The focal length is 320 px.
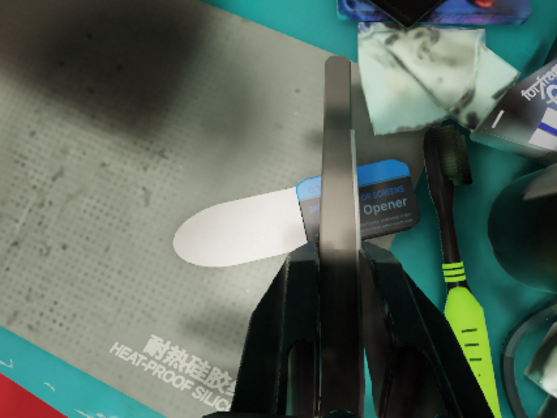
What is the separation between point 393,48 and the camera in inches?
6.62

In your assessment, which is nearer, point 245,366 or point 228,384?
point 245,366

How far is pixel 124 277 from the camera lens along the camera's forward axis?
17.5 centimetres

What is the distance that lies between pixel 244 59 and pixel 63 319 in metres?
0.17

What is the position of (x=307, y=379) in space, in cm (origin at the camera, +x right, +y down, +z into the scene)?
(0.6, 3.4, 6.2)

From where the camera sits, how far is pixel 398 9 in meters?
0.17

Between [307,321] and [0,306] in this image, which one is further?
[0,306]

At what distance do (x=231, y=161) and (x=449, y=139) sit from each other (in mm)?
110

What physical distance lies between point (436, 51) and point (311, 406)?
0.18m

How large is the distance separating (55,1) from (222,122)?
129mm

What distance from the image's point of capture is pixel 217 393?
0.16 metres

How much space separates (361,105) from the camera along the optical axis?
0.17 meters

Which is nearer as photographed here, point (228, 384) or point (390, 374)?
point (390, 374)

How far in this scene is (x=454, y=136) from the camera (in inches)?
5.69

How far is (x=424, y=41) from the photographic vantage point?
6.58 inches

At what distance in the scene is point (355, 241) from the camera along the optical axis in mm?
97

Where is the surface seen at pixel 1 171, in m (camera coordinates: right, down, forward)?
(-0.157, -0.021, 0.192)
